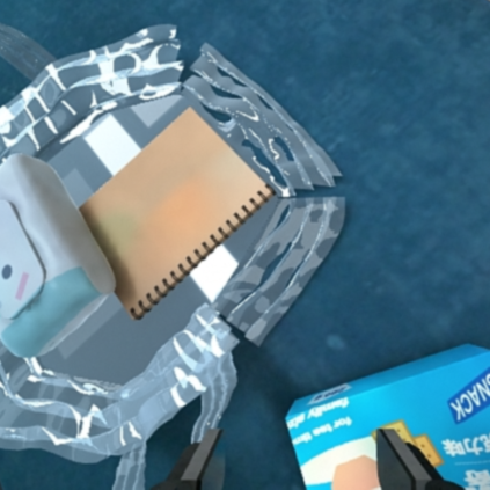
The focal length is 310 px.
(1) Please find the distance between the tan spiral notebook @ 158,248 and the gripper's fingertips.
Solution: 25 cm
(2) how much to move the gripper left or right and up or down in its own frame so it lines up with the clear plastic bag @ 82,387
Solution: left 20 cm, down 3 cm
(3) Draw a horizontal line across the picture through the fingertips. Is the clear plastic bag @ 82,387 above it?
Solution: yes
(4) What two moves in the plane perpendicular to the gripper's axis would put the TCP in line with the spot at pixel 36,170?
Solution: left 26 cm, up 18 cm
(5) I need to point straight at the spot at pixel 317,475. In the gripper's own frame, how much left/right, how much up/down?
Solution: right 2 cm, down 7 cm
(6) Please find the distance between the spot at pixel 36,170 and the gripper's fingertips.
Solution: 36 cm
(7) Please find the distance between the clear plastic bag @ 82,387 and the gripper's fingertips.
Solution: 27 cm
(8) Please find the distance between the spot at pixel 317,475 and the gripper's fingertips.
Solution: 12 cm
